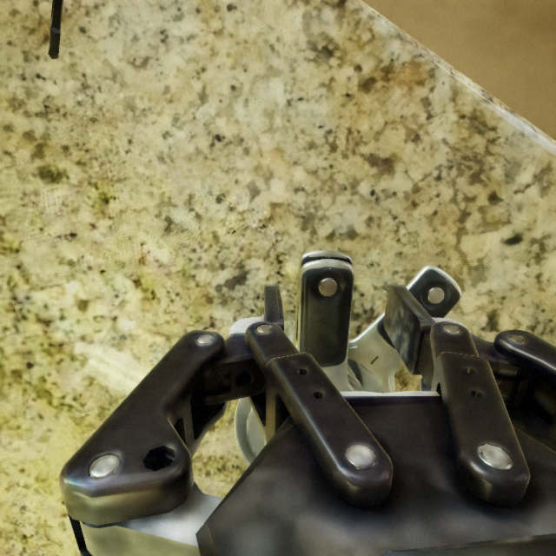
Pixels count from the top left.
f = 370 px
Counting only the direction the gripper points, the point at (547,241) is ahead of the jaw tips by 7.2 cm.
With respect to the fingers, the point at (31,6) is located on the left.
The lateral shift required before the jaws line up with the point at (547,241) is 15.1 cm right.
